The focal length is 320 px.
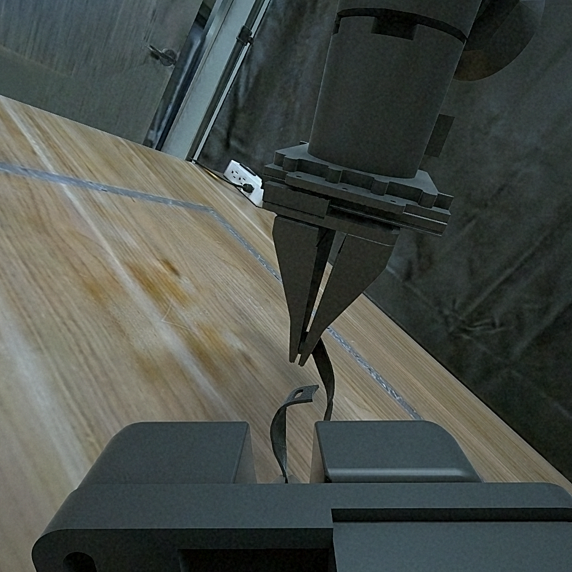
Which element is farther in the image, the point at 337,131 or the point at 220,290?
the point at 220,290

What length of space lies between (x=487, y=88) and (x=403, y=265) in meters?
0.343

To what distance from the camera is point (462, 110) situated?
1.941 feet

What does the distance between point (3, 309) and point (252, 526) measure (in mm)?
256

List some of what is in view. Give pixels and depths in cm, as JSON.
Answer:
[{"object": "white box", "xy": [235, 173], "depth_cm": 79.4}]

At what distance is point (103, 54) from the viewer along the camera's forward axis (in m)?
1.501

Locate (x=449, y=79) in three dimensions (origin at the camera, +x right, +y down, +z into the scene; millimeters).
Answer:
(69, -87, 135)

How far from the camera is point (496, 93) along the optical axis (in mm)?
572

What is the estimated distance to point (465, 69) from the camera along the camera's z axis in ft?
0.607

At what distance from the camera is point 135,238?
366mm

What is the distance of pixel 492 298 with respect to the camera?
58.4cm

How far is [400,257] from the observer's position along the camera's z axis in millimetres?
665

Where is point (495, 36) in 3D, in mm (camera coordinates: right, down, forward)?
(101, -121, 156)

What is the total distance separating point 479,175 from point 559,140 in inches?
4.83

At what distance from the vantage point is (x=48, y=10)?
50.59 inches

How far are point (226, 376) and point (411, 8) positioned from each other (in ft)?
0.857

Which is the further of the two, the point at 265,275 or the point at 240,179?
the point at 240,179

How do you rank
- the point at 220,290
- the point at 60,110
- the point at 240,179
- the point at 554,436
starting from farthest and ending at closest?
the point at 60,110 > the point at 240,179 > the point at 554,436 > the point at 220,290
